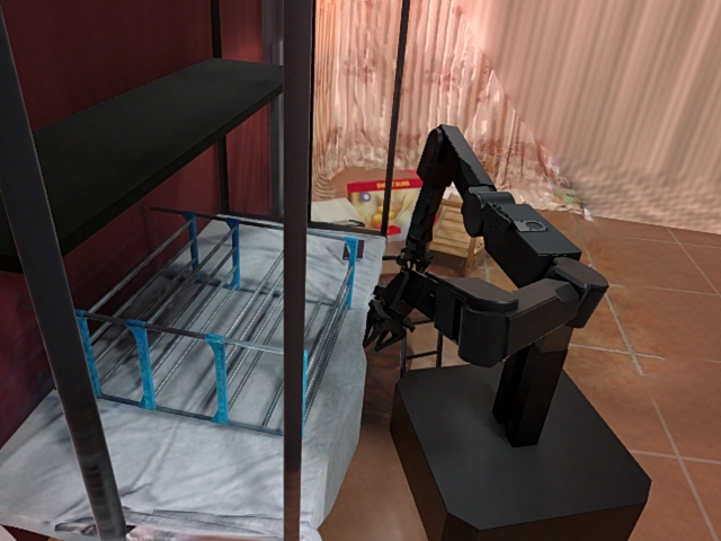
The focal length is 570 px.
> I need to know: is the surface at (616, 494) over 0.78 metres from the camera? (Y/N)
Y
> Estimate depth: the surface at (616, 440). In metres, please.
1.70
> Could you estimate how far the surface at (445, 233) is from the camera in metres?
3.06
> At what distance from the camera does the surface at (219, 396) appear in metres?
1.31
> What's the length of the vector from the surface at (219, 396) to the surface at (616, 440) in metres?
1.18
> Which is at a greater distance from the camera, the surface at (399, 310) or the surface at (350, 191)?
surface at (350, 191)
> Camera distance of the surface at (462, 253) in metres?
2.85
